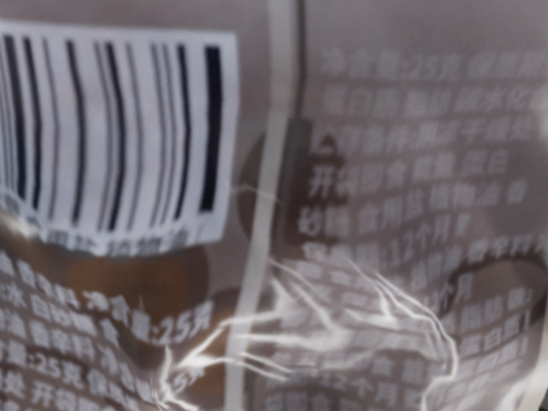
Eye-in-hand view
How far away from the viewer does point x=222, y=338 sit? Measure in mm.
~81 millimetres
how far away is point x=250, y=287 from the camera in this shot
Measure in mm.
~79 millimetres
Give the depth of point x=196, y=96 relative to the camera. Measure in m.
~0.076 metres
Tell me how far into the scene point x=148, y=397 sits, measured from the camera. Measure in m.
~0.078 metres
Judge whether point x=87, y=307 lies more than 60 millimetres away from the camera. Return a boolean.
true
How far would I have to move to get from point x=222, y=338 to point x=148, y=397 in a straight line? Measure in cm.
~0.9 centimetres
